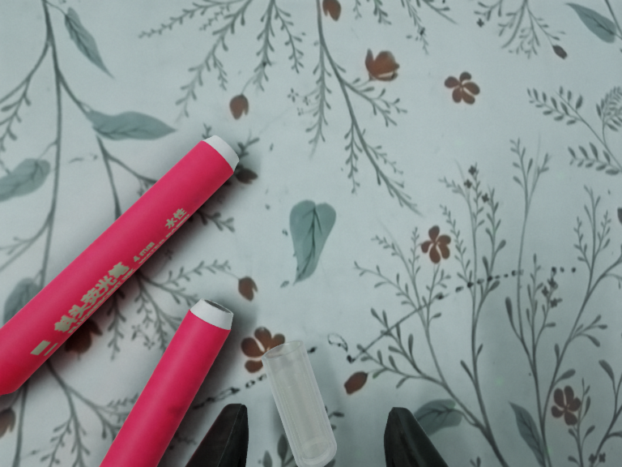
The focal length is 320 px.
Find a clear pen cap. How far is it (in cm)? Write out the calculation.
Location: (296, 374)
Endpoints: (279, 412), (322, 398)
Size in the image = √((322 - 279)² + (412 - 398)²) = 45 px
Physical size ≈ 1.5 cm
Depth = focal length × physical size / size in the image = 320 × 1.5 / 45 = 10.7 cm
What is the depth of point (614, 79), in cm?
16.5
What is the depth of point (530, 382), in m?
0.135
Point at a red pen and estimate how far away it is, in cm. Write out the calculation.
Location: (165, 400)
Endpoints: (149, 379), (191, 403)
Size in the image = √((191 - 149)² + (403 - 379)²) = 48 px
Physical size ≈ 1.5 cm
Depth = focal length × physical size / size in the image = 320 × 1.5 / 48 = 10.0 cm
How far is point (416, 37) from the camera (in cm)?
14.3
